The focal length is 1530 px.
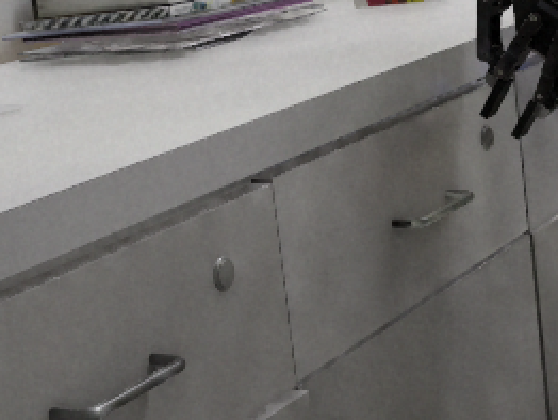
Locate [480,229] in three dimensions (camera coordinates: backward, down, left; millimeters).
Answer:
(-1438, 18, -188)

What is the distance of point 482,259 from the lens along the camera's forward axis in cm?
144.3

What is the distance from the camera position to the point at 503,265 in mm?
1481

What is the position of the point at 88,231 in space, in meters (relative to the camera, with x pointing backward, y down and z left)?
(-0.955, 0.013, 0.119)

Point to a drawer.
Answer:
(339, 212)

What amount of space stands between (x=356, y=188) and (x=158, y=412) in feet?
0.997

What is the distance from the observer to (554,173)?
1.592 m

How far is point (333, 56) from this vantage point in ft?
4.671

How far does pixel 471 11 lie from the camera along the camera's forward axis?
166.7 cm

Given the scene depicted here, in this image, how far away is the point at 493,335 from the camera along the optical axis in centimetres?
146.1

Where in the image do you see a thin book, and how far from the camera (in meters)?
(201, 3), 1.661 meters

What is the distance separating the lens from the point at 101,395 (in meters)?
0.965

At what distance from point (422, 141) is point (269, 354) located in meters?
0.296

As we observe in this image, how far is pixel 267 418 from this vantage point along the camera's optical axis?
111.2 centimetres
